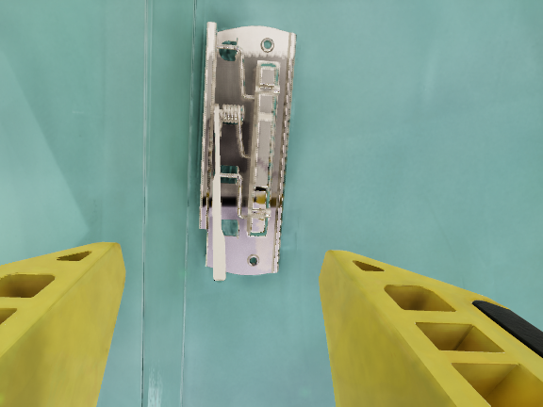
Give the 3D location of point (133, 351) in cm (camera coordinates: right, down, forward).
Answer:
(-6.2, 6.6, 14.7)

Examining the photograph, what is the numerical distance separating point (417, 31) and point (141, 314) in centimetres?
16.5

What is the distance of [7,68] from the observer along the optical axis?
123 millimetres

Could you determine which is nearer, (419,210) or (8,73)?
(8,73)

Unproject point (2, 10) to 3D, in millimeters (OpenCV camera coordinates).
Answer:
(-101, -72, 120)

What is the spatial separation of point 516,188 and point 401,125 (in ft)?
0.196

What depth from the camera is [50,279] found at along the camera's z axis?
6.6 cm

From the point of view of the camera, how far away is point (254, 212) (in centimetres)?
13.7

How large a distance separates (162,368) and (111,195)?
3.19 inches

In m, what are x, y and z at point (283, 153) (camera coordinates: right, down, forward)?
(0.004, -0.021, 0.141)

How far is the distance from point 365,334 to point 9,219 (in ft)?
0.465

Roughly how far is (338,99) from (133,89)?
0.082m

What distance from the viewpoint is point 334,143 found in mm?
145

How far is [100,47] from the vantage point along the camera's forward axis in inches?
4.93

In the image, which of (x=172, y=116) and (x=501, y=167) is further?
(x=501, y=167)

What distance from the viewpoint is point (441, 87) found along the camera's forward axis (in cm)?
14.9

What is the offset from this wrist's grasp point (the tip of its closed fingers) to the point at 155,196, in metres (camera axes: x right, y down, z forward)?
(-0.035, -0.018, 0.040)

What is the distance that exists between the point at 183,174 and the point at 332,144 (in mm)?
63

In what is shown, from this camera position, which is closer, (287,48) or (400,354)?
(400,354)

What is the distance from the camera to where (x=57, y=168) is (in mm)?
131

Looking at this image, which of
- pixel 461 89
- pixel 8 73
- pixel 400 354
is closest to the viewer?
pixel 400 354

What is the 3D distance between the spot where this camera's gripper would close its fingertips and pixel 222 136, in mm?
58

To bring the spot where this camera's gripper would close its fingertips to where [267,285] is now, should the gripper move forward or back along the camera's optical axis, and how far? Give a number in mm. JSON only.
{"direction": "forward", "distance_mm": 53}

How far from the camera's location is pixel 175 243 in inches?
5.57

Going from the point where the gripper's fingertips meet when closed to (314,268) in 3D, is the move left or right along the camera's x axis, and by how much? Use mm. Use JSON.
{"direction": "right", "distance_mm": 32}

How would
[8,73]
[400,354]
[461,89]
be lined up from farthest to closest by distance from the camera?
[461,89]
[8,73]
[400,354]

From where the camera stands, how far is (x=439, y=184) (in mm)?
155
